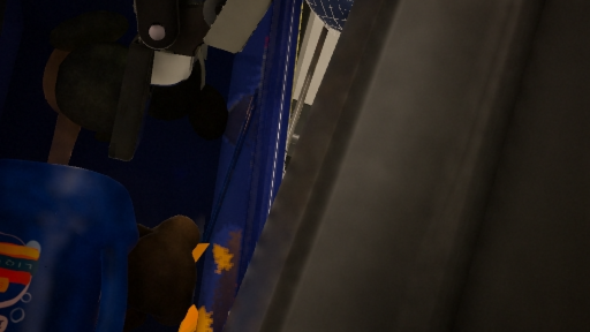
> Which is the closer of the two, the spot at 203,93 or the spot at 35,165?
The spot at 35,165
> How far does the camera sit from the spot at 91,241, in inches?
20.8 inches
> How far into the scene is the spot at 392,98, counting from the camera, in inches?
12.0 inches
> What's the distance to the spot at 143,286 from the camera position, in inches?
22.1 inches
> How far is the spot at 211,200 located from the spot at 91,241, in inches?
4.0 inches
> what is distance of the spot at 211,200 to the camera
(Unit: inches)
24.5 inches
